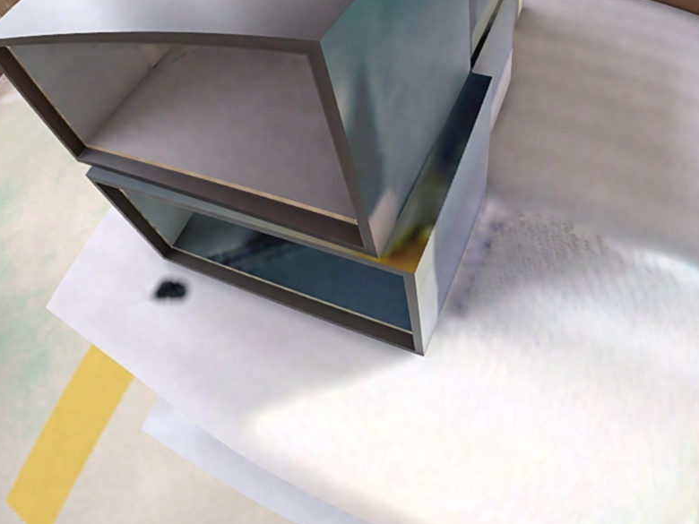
- camera distance pixel [520, 11] minus pixel [469, 237]: 12.2 cm
- distance from camera to pixel [316, 101]: 24.7 cm
- camera proximity pixel [266, 85] vs pixel [334, 523]: Pixel [266, 85]
